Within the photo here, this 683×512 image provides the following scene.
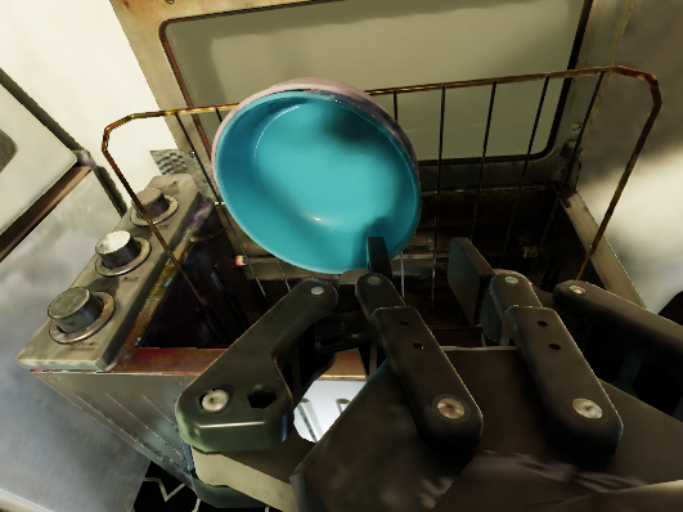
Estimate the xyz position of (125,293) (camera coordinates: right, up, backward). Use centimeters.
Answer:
(-16.6, -2.8, -29.8)

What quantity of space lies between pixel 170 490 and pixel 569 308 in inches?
27.22

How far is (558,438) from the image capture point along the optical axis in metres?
0.074

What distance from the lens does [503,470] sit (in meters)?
0.070

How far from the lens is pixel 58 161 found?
1.304 feet

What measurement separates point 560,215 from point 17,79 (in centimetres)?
54.0

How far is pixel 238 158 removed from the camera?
8.84 inches

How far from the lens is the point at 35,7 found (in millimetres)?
332

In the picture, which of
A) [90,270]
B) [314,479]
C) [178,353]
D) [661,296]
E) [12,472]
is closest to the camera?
[314,479]

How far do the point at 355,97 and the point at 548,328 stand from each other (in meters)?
0.130

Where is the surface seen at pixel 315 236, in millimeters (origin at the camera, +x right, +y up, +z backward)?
(-18, 15, -263)

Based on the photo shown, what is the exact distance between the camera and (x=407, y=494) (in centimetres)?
6.6

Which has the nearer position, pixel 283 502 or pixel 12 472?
pixel 283 502

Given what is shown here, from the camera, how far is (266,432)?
7.9cm

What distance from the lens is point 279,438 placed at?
8.1cm

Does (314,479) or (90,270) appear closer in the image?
(314,479)

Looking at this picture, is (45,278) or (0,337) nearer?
(0,337)

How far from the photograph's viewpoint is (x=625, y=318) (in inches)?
4.25

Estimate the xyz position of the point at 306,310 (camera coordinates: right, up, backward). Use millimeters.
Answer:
(-10, -15, -112)

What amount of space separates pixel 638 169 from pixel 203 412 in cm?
48.2

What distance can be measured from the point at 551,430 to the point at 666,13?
1.266 feet

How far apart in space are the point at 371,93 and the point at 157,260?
221mm

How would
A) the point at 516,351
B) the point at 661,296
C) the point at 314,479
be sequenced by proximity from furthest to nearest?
the point at 661,296, the point at 516,351, the point at 314,479
